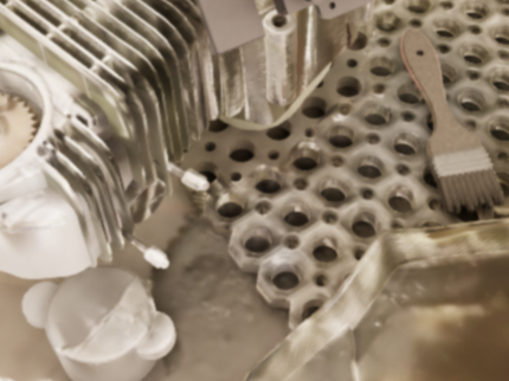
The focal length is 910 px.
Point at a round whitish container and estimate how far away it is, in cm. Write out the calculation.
Position in the image: (91, 330)
Opposite edges: (56, 355), (147, 286)
Apparent size = sqrt((147 - 56)^2 + (355 - 286)^2) = 114 px
Actual size: about 7.6 cm
Depth = focal length * actual size / apparent size = 910 * 7.6 / 114 = 60.7 cm
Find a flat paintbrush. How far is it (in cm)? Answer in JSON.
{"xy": [459, 161], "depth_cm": 73.1}
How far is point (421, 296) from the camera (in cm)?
67.2
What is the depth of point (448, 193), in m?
0.71
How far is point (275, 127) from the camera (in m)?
0.78
